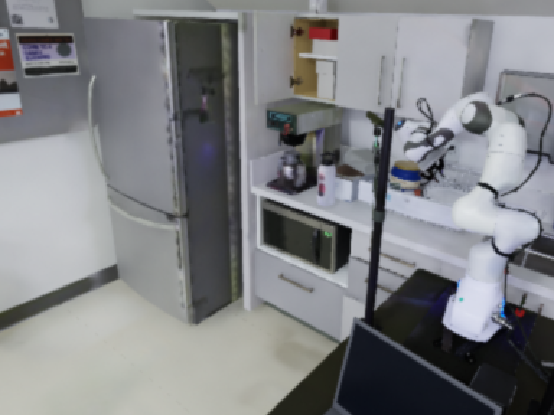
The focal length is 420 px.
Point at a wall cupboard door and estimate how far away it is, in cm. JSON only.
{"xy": [378, 41], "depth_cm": 203.2}
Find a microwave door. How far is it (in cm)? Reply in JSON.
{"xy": [302, 237], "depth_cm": 231.1}
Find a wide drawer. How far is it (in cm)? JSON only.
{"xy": [328, 299], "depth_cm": 226.4}
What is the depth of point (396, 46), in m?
1.992
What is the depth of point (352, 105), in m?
2.210
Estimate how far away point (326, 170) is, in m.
2.092
